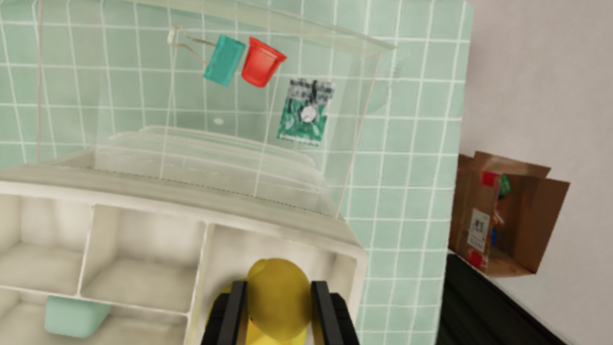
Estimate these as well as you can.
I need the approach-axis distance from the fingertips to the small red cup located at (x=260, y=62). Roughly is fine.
9 centimetres
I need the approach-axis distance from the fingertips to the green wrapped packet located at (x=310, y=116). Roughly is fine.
11 centimetres
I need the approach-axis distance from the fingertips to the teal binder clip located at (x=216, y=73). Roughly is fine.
11 centimetres
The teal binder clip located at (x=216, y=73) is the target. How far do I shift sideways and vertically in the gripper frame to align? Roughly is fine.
5 centimetres left, then 11 centimetres up
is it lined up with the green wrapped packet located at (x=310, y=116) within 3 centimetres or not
No
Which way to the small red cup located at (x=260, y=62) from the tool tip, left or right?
Left
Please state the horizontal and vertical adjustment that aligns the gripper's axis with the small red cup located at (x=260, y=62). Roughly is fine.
1 centimetre left, then 12 centimetres up
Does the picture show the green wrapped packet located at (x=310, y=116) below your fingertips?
No
